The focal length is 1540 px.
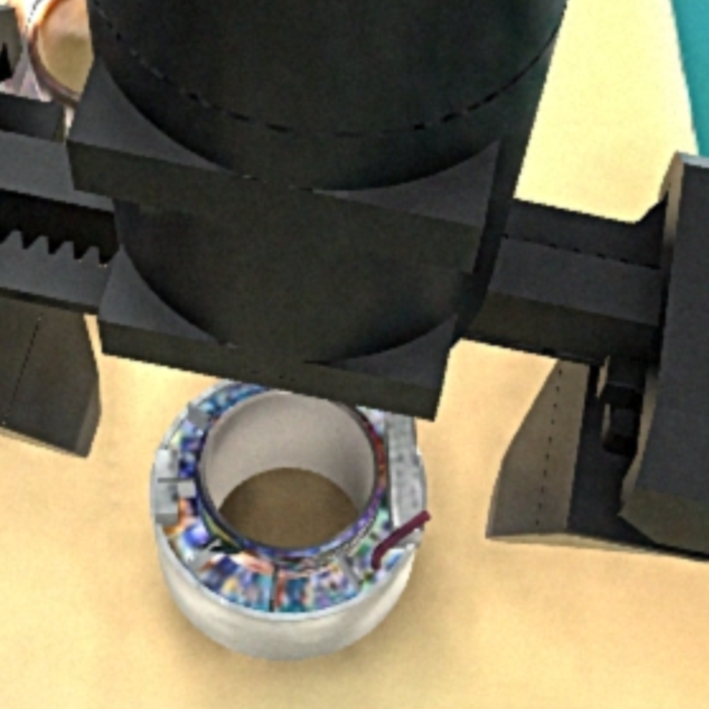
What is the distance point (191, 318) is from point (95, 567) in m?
0.136

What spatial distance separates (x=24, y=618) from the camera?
328 millimetres

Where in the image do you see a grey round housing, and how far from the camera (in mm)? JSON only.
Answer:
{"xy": [318, 580], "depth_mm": 307}

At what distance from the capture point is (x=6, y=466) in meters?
0.344

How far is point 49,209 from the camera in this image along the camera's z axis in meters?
0.236

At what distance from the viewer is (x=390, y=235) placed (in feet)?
0.592

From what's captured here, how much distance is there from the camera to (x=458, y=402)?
357 mm

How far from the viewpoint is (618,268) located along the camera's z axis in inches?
9.23

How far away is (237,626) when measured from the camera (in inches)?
12.23

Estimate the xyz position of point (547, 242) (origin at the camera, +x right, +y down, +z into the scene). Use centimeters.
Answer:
(3.1, -1.8, 24.4)

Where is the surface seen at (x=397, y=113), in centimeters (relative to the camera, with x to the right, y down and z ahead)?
(0.5, -2.6, 16.5)

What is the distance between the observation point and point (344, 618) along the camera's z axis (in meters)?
0.309
